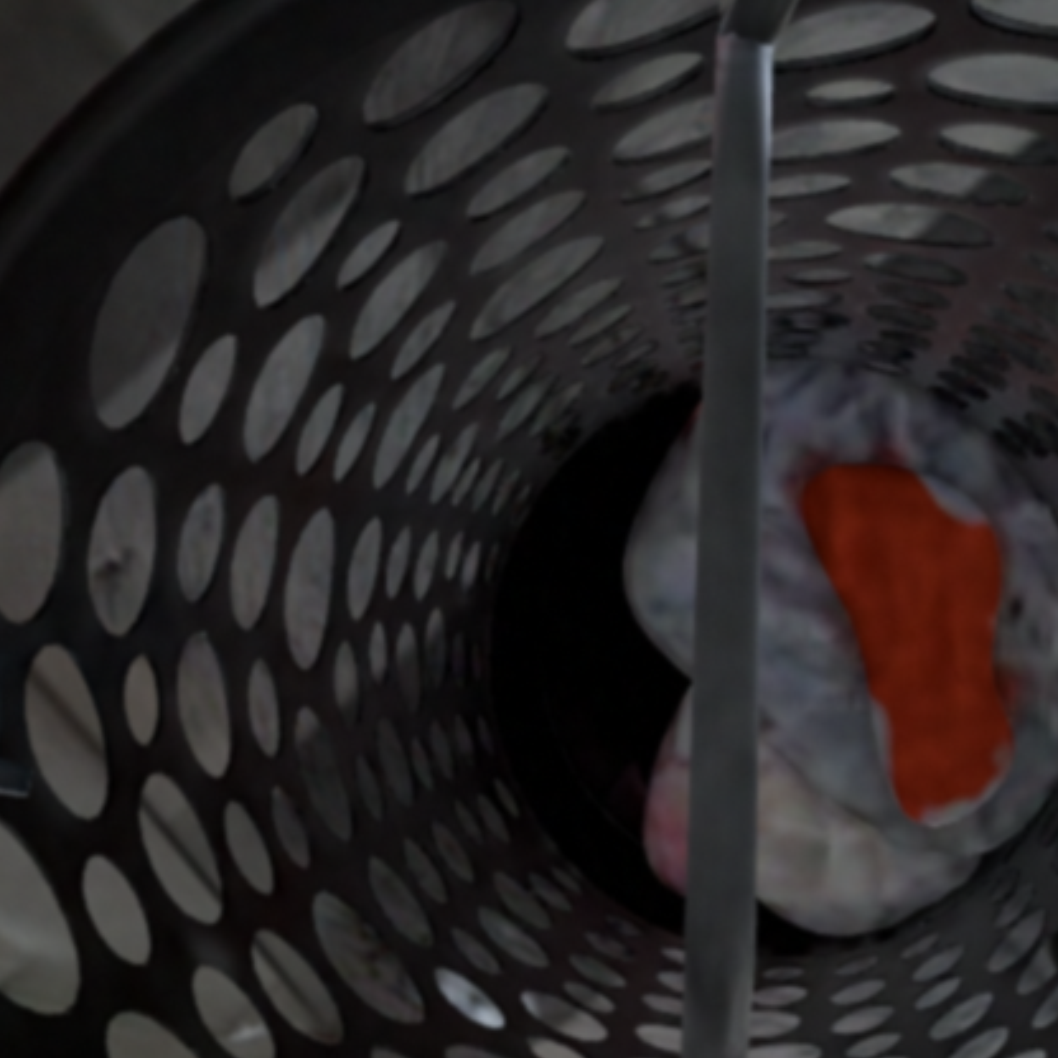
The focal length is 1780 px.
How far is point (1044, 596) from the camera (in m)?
0.853
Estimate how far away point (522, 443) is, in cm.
79.4
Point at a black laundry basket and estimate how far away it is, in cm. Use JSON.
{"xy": [316, 16], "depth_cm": 37.3}
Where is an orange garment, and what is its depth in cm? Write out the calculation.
Location: (937, 604)
Endpoints: (878, 463), (986, 800)
Apparent span = √((986 - 878)² + (800 - 463)²) = 354 px
Real span ≈ 16.4 cm
Depth = focal length × real span / apparent span = 1780 × 16.4 / 354 = 82.5 cm
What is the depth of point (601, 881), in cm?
88.6
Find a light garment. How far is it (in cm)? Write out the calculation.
Location: (840, 853)
Endpoints: (803, 927), (859, 819)
Apparent span = √((859 - 803)² + (927 - 819)²) = 122 px
Real span ≈ 6.3 cm
Depth = focal length × real span / apparent span = 1780 × 6.3 / 122 = 91.9 cm
